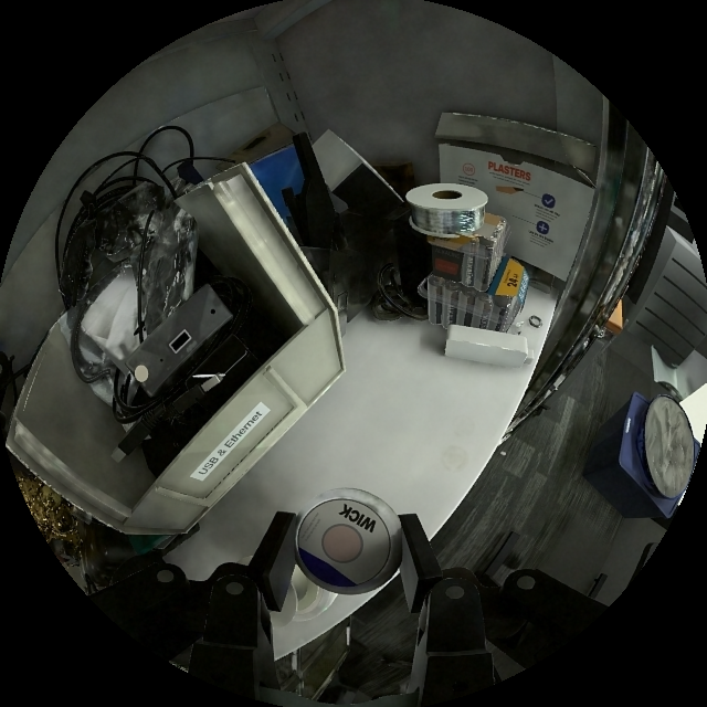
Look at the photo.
**Is pixel (476, 160) located more distant from the camera compared to the dark blue tub at (616, 434)?**
No

**How far is the grey storage bin at (310, 326) from where the picture was taken? (in cm) Leave out the unit.**
13.9

**the white spool at (430, 210) further from lens than pixel (425, 379)**
No

**the camera and pixel (281, 273) less than 5cm apart?**
No

